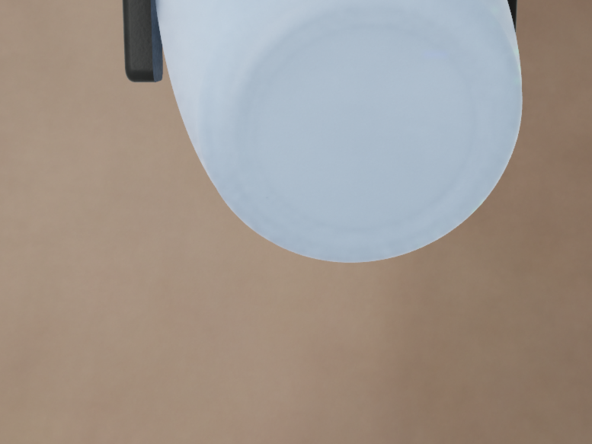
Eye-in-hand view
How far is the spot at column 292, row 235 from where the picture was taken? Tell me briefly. Around 18.5 centimeters.
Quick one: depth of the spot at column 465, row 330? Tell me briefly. Around 48.2 centimeters.
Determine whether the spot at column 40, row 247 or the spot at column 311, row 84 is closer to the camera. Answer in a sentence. The spot at column 311, row 84 is in front.
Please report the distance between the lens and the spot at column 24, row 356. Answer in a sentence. That's 47.3 centimeters.
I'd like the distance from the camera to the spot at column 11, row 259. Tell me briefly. Close to 48.5 centimeters.
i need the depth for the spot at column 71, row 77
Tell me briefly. Close to 51.0 centimeters.
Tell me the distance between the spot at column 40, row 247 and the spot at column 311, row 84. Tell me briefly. ~33.9 centimeters
